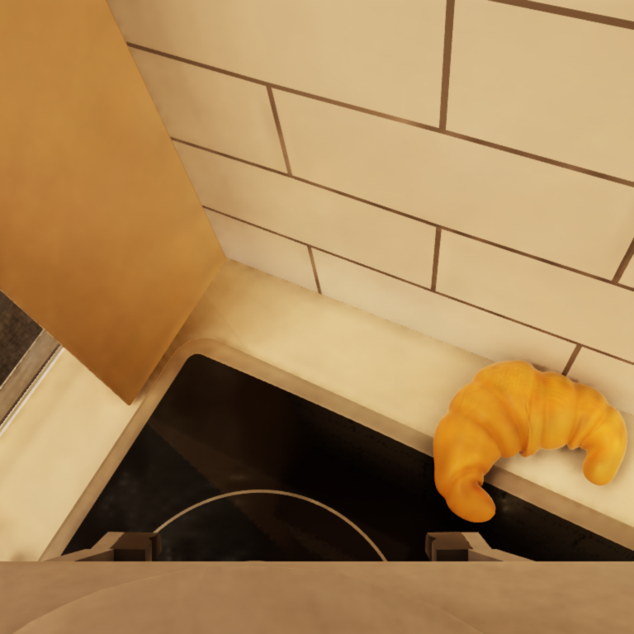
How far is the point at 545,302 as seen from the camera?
195mm

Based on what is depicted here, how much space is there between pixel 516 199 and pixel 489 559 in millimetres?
90

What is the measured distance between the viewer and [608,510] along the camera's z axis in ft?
0.703

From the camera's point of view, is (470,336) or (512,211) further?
(470,336)

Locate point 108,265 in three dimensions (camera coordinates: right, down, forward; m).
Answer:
(-0.068, -0.017, 0.213)

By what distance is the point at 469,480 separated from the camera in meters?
0.206

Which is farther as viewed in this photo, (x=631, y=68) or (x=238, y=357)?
(x=238, y=357)

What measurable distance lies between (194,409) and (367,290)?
8.0 cm

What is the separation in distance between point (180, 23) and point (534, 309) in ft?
0.430

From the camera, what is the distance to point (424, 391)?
242mm

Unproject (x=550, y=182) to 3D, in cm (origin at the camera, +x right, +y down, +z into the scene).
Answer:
(5.5, -3.2, 15.2)

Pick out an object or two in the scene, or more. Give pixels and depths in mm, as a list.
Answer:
- golden orange croissant (480, 418): 211 mm

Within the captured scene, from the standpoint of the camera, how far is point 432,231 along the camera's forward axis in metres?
0.192

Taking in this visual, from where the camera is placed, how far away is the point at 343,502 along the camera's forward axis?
0.730ft

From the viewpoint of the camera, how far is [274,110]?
179 mm

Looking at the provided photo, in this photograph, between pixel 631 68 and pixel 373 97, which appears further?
pixel 373 97

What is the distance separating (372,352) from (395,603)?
0.193 meters

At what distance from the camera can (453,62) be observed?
0.137m
